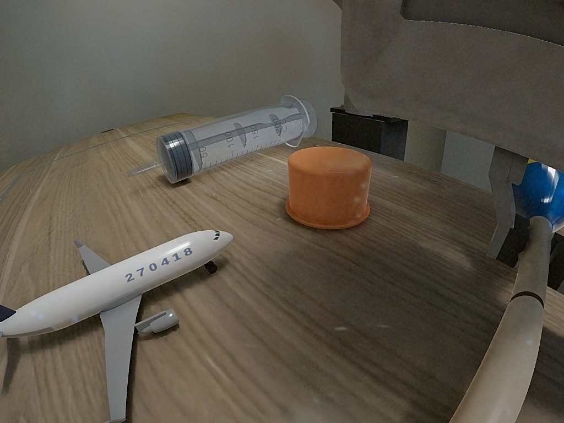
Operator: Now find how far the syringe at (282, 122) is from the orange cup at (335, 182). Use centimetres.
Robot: 15.6 cm
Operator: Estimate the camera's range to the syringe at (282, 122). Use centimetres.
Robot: 28.1 cm
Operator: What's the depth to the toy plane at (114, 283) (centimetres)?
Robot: 9.4 cm
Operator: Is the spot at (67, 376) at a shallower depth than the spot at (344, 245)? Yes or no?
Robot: Yes
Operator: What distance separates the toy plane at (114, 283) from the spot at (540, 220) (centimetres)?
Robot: 18.4 cm
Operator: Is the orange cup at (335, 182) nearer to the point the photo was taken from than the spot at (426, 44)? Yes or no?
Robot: No
